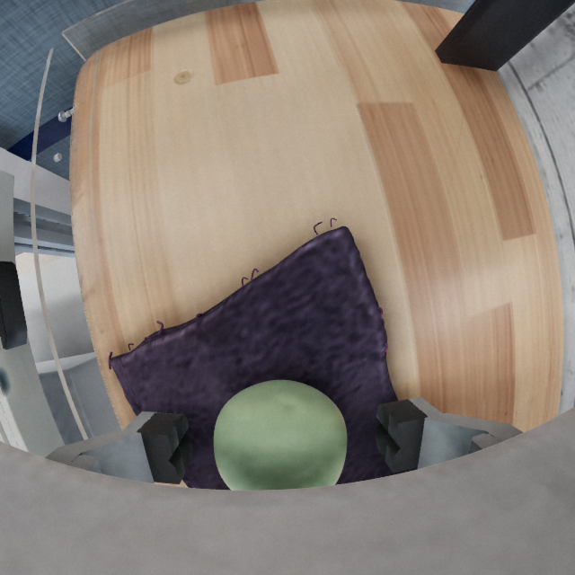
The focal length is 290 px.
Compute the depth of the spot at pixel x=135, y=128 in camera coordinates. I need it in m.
0.106 meters

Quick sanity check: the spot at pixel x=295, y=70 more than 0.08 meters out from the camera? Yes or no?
yes

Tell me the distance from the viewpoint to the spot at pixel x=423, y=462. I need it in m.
0.067 meters

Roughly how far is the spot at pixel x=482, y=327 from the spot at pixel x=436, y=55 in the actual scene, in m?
0.148 meters

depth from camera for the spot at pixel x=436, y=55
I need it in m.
0.110 meters

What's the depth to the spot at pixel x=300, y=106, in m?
0.108 meters

